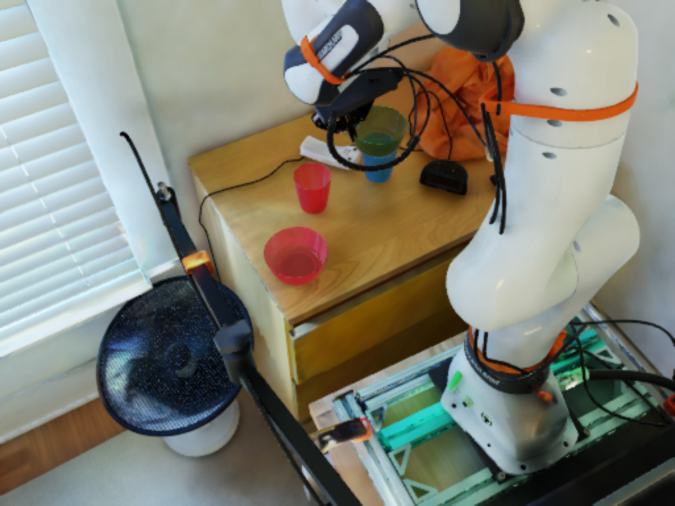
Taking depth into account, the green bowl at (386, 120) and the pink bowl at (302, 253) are 13.3 inches apart.
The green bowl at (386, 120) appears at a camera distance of 49.2 inches.
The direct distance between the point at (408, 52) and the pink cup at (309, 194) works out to 21.8 inches.
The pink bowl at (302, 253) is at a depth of 45.8 inches.
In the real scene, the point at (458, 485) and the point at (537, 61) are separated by 24.6 inches, point to point.
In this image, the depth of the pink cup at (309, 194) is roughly 45.9 inches.
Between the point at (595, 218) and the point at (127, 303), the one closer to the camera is the point at (595, 218).
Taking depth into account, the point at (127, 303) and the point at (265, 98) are 24.3 inches apart.
